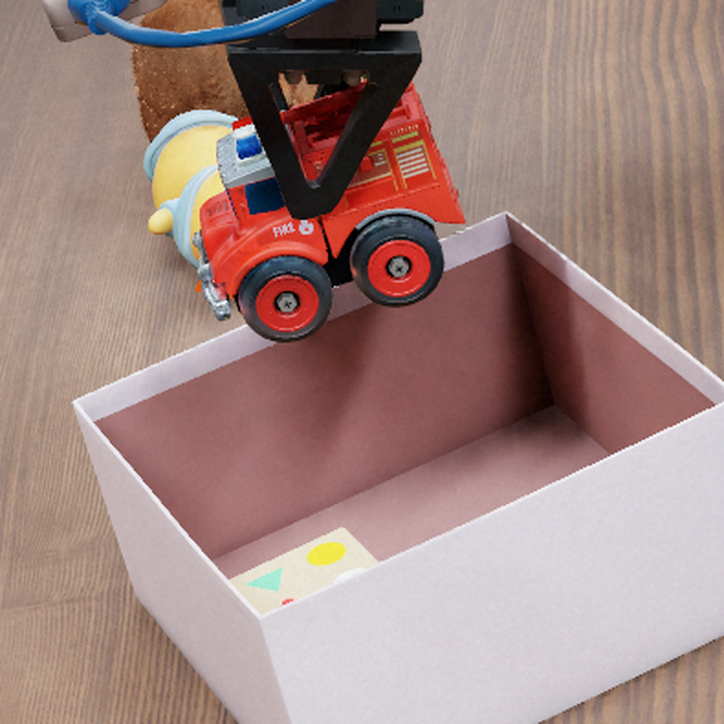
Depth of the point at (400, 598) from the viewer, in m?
The point at (400, 598) has a depth from the camera of 1.27 m.
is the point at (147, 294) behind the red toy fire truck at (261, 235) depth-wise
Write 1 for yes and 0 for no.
1
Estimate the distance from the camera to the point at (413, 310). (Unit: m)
In camera coordinates, the point at (413, 310) has a depth of 1.45 m.
